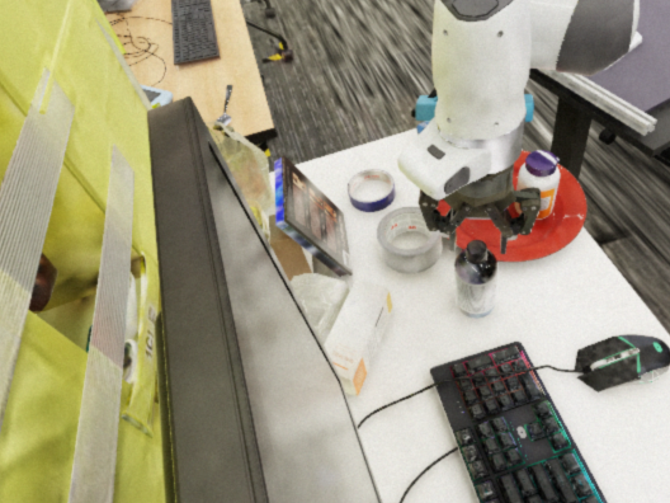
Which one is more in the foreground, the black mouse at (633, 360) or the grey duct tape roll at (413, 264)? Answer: black mouse
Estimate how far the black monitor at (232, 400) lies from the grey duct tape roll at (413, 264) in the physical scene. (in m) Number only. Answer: 0.624
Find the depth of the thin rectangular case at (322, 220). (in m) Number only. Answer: 0.797
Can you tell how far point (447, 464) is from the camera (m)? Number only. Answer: 0.612
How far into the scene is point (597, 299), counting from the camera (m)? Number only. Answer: 0.694
